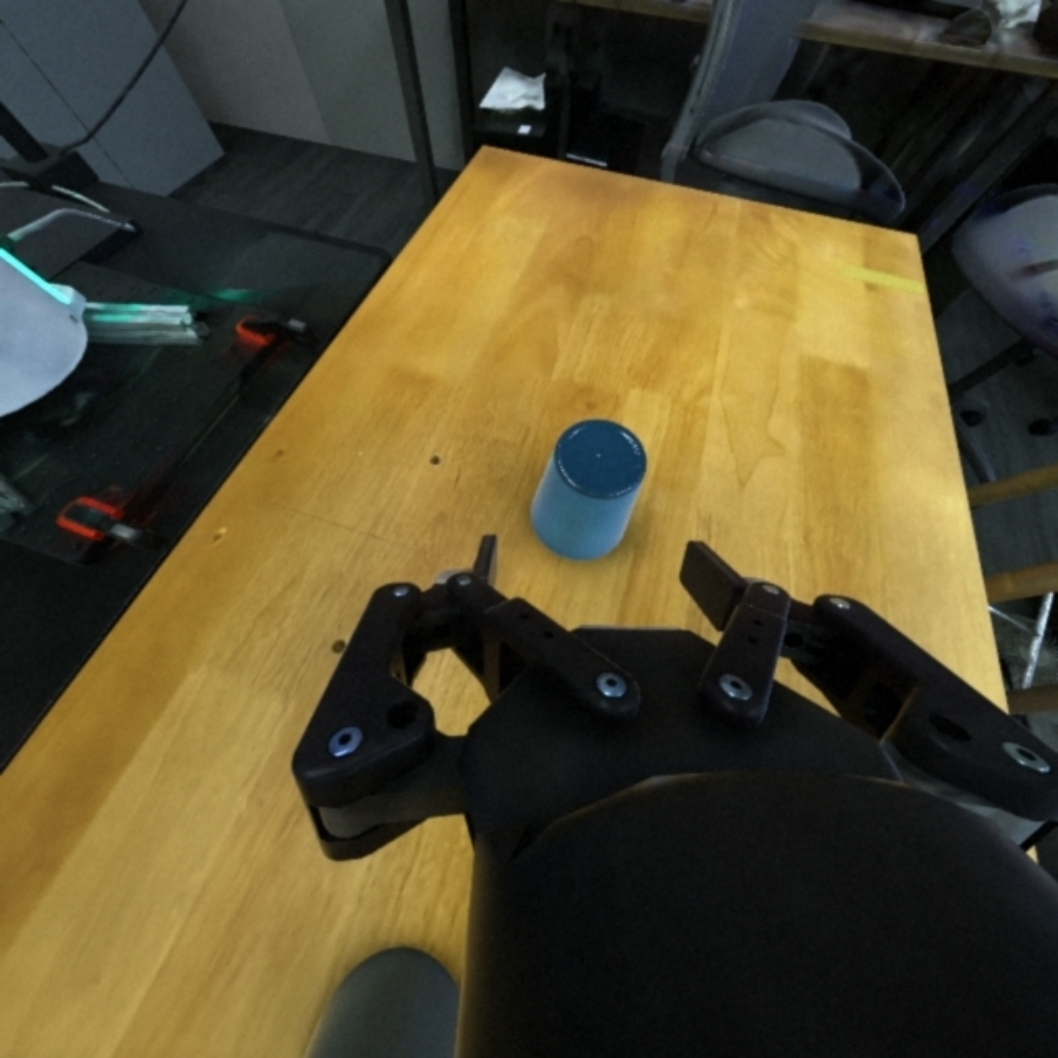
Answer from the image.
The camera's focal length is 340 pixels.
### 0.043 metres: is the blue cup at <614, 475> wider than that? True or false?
true

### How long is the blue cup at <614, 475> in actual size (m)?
0.102

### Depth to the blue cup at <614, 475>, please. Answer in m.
0.198

